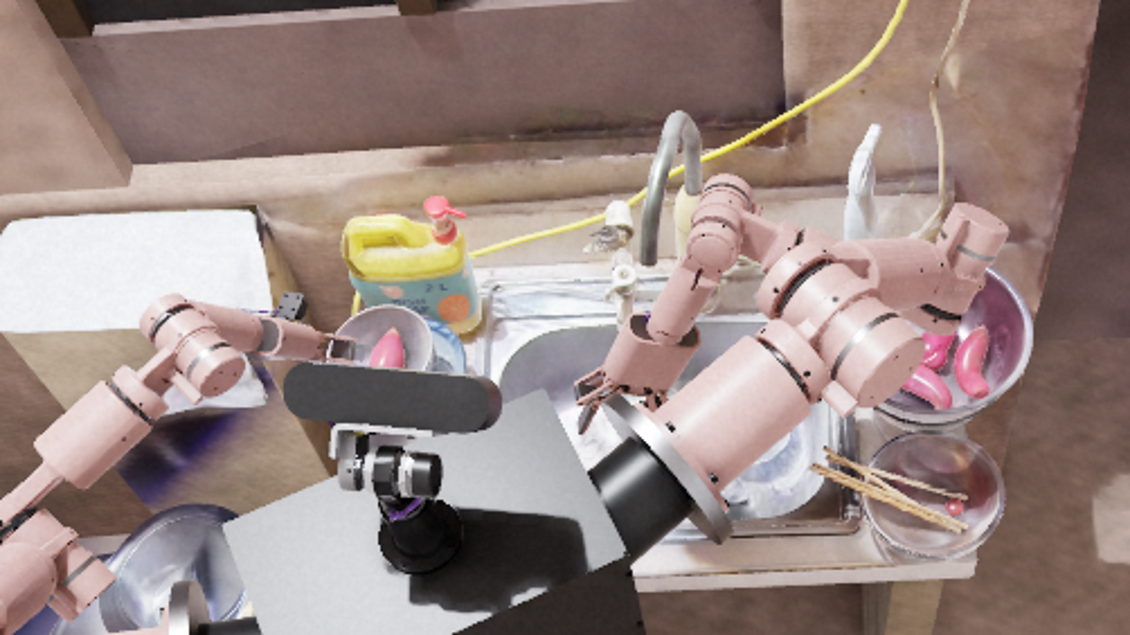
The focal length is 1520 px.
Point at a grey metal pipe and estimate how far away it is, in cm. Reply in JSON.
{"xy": [662, 163], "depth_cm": 171.0}
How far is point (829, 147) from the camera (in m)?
2.031
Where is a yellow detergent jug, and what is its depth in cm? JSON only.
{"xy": [392, 255], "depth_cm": 196.0}
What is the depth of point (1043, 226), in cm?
218.1
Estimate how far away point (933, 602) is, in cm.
212.7
